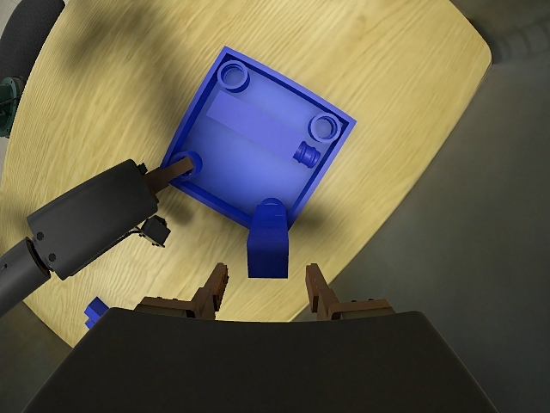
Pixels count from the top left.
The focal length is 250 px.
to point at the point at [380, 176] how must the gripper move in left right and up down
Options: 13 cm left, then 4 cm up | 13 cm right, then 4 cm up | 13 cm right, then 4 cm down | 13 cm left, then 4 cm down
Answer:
13 cm right, then 4 cm up
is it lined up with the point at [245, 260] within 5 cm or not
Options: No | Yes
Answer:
No
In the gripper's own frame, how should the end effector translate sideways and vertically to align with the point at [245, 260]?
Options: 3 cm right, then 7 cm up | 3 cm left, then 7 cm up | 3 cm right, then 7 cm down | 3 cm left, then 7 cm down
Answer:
3 cm left, then 7 cm down
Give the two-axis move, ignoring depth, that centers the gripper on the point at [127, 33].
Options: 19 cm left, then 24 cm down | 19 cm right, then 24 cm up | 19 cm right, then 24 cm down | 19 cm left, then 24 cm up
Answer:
19 cm left, then 24 cm up
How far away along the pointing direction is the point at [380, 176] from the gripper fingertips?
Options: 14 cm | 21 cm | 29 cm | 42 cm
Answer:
14 cm
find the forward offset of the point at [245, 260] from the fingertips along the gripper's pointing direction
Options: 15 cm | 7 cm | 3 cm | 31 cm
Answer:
15 cm
